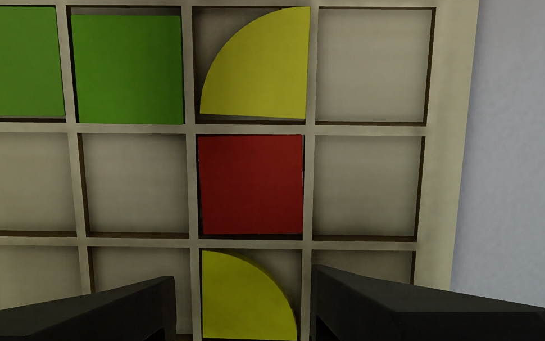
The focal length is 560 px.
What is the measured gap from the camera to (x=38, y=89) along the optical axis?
12.9 cm

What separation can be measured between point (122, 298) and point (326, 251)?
0.063 meters

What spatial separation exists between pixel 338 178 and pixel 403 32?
0.037 meters

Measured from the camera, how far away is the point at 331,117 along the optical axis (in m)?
0.133

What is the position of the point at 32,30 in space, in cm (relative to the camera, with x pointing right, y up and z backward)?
(-5.4, 3.1, -12.5)

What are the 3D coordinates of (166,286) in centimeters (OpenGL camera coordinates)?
(-2.3, -2.6, -12.3)

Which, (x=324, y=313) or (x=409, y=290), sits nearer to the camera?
(x=409, y=290)

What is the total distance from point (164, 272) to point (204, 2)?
0.068 metres

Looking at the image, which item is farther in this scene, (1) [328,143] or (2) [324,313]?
(1) [328,143]

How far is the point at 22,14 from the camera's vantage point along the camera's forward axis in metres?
0.124

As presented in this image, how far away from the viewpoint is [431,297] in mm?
72

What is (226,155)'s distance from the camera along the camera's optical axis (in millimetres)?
132

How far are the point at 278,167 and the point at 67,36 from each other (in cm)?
5.6

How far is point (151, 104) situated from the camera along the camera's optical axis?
0.425ft

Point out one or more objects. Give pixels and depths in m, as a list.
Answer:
- green square tile [147, 59]: 0.127 m
- red square tile [252, 194]: 0.135 m
- yellow quarter round tile [237, 313]: 0.143 m

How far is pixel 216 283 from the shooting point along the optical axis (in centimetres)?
14.1

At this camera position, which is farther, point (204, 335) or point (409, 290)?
point (204, 335)

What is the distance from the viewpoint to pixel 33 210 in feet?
0.460
